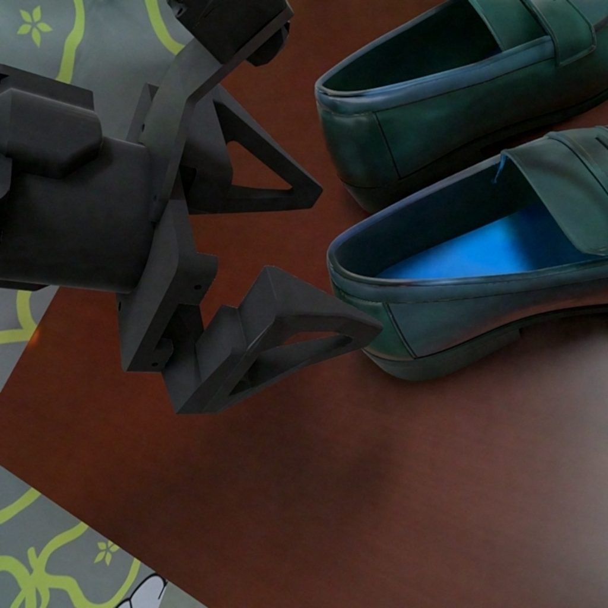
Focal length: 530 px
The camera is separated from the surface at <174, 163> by 16.7 cm.
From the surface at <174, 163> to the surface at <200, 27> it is 4.1 cm.
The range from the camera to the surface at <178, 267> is 16.0 cm.
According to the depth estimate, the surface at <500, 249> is 31.5 cm from the camera.
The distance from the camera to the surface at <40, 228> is 16.5 cm.
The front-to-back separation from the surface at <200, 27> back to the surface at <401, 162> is 20.5 cm.
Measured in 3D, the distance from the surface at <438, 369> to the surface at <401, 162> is 13.7 cm.
